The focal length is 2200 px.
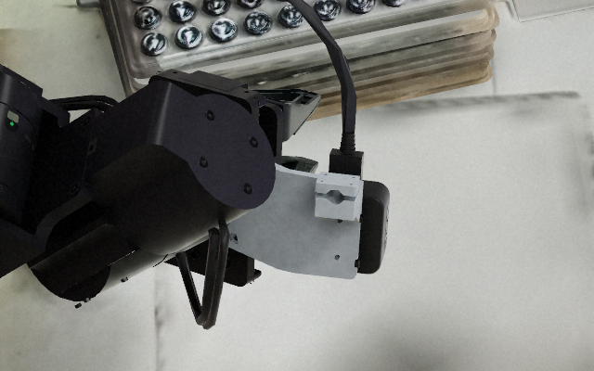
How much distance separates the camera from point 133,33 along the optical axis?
1274mm

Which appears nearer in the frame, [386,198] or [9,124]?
[9,124]

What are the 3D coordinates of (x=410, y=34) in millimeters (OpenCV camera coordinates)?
(66, -88, 1280)

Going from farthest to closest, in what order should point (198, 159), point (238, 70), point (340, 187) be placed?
point (238, 70) → point (340, 187) → point (198, 159)

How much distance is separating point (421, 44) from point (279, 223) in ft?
0.82

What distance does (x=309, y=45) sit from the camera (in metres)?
1.27

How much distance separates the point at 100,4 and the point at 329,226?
1.140 feet

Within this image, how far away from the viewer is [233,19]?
1279 mm

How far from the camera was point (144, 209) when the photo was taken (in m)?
0.99

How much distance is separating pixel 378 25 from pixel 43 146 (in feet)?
0.99

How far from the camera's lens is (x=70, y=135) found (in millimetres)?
1021

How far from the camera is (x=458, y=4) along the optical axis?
128.3 cm

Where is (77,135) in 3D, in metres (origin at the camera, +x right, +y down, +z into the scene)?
(-0.101, -0.023, 1.015)

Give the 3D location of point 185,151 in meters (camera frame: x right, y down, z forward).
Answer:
(-0.049, -0.015, 0.971)

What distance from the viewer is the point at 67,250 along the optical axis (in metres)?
1.03

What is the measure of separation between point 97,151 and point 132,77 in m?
0.28

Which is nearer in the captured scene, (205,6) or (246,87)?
(246,87)

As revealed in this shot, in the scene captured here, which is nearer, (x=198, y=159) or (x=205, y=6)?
(x=198, y=159)

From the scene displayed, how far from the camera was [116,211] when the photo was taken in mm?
1004

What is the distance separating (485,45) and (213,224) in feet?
1.21

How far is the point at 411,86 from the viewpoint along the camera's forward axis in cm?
132.4

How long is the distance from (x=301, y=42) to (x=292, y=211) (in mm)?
219

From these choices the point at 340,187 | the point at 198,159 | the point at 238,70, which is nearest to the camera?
the point at 198,159
